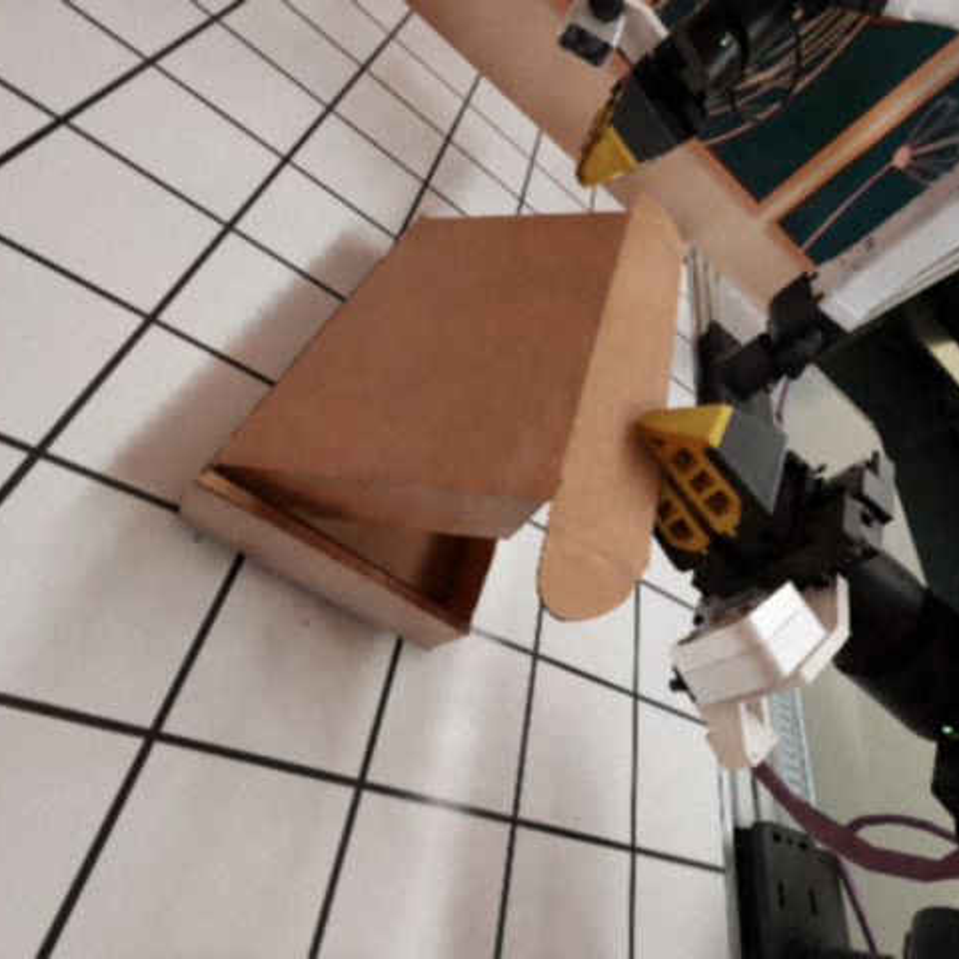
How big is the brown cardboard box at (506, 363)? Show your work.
Actual size ≈ 29.7 cm
Edges: (368, 621), (588, 211)
Size in the image = sqrt((588 - 368)^2 + (621 - 211)^2) = 465 px
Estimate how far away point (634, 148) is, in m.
0.422
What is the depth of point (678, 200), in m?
0.871
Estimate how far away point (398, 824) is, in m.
0.287
